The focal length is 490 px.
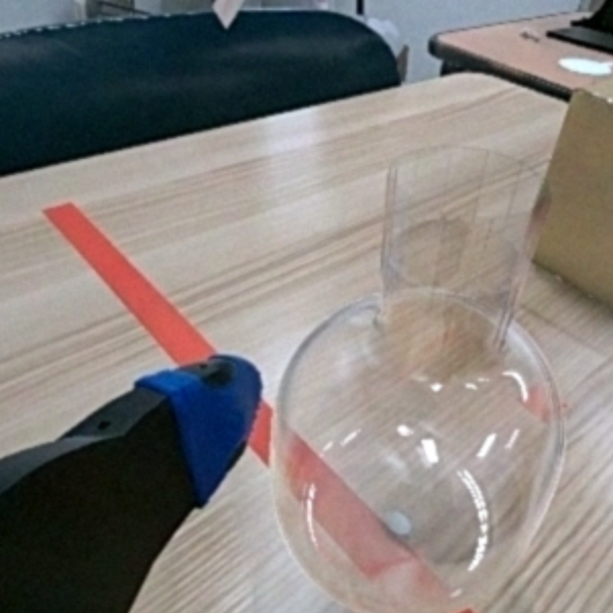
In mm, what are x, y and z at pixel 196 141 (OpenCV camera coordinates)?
(-86, -135, 483)

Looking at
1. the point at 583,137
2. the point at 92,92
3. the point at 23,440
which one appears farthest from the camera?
the point at 92,92

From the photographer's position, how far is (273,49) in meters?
0.58

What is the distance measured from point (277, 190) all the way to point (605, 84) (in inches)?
9.21

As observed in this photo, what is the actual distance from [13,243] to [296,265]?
17.7 centimetres

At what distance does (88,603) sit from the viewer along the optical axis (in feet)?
0.25

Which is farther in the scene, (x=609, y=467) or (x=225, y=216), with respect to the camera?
(x=225, y=216)

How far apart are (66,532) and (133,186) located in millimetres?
373

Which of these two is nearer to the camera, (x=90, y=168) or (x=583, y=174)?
(x=583, y=174)

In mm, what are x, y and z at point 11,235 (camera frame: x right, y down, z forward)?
(-180, -38, 364)

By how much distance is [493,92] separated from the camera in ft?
1.97

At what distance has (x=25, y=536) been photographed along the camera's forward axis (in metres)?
0.07

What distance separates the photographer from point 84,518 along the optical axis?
7.6 cm

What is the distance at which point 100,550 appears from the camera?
79 millimetres

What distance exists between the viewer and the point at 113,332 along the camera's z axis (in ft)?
0.93

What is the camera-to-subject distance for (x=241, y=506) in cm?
19.4

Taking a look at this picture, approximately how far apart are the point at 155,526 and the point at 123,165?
39.6 cm
